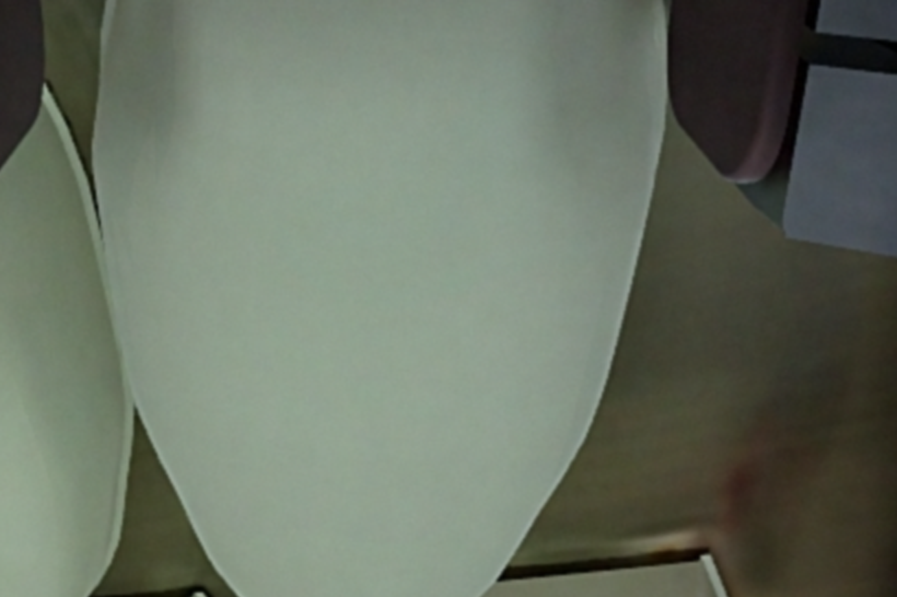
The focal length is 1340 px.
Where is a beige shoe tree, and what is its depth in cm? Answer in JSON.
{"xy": [495, 62], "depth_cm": 13.1}
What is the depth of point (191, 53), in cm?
13.5
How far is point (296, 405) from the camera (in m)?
0.170
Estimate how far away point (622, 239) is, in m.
0.164
